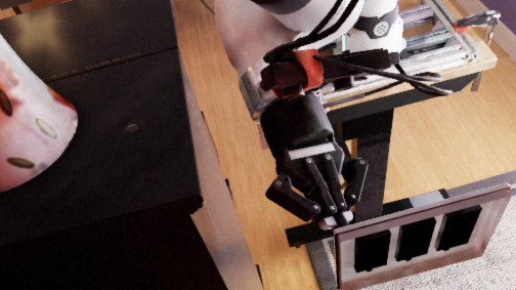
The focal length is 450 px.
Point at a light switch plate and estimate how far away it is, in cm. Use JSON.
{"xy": [443, 235], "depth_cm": 46.8}
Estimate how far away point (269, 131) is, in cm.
50.9
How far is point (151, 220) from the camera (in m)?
0.40
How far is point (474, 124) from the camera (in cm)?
203.0
